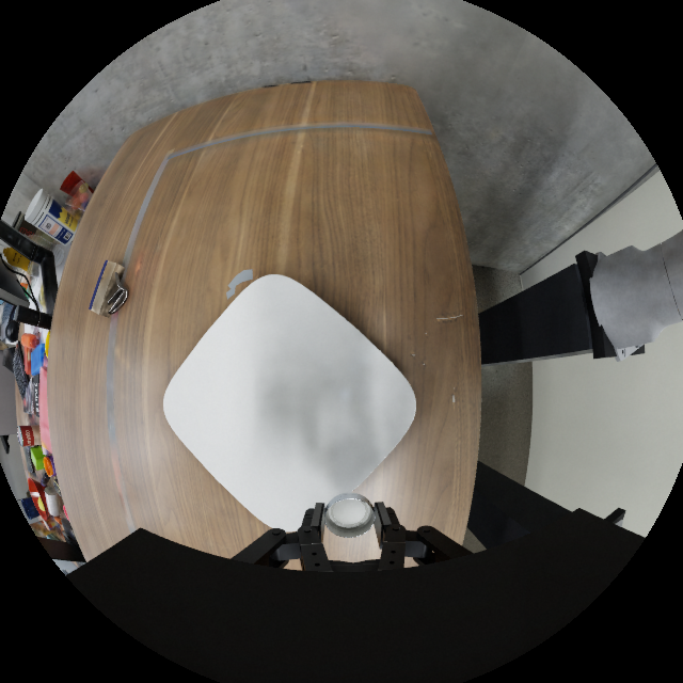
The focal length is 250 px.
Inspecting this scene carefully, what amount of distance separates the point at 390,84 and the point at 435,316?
528 millimetres

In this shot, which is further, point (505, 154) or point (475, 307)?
point (505, 154)

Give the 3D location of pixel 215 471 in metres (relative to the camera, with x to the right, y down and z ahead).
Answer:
(-0.130, 0.134, 0.210)

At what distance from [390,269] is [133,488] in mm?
442

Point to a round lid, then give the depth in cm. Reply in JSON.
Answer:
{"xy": [358, 512], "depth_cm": 16.7}

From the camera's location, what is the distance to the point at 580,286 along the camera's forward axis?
0.259m

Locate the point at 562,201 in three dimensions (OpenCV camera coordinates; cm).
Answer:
(80.8, -51.2, 54.9)

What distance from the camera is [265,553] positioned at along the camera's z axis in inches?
3.68

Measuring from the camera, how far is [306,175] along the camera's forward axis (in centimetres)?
27.6

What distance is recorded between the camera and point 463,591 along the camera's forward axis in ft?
0.062

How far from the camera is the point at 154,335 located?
247 mm

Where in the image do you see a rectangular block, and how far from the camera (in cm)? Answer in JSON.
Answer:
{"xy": [110, 288], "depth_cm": 24.1}

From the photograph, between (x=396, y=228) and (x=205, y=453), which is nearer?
(x=205, y=453)

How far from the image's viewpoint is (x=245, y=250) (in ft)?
0.855

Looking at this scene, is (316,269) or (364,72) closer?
(316,269)

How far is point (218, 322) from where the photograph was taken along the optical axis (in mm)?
229

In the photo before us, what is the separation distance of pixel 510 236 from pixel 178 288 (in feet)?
3.915

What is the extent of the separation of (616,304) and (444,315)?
283 millimetres

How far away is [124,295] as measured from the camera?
247 millimetres

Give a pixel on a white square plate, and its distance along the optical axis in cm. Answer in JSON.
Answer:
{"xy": [269, 367], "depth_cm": 23.6}
